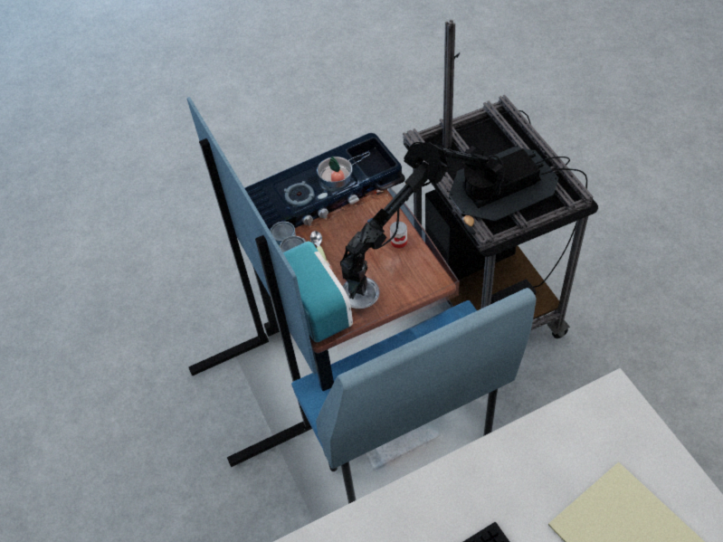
Input: Order point (5, 430) and the silver pot at (327, 173) by distance to the camera: which is closest? Tell me briefly.
Output: The silver pot at (327, 173) is closest.
Input: Distance of point (210, 523) relative to the silver pot at (327, 173)? Tell me briefly.
Output: It comes to 111 centimeters.
Input: Please tell me the depth of point (641, 293) as seen from the camera. Tell me briefly.
Output: Its depth is about 291 centimeters.
Input: Distance from camera to point (696, 388): does it exceed 200 centimeters? True or false?
Output: true
Input: Am I right that point (292, 507) is closer to the camera than point (150, 309), or not? True or false?
Output: true
Input: How far away from the viewer does point (210, 523) sit? Tell me briefly.
Output: The camera is 251 centimeters from point (210, 523).
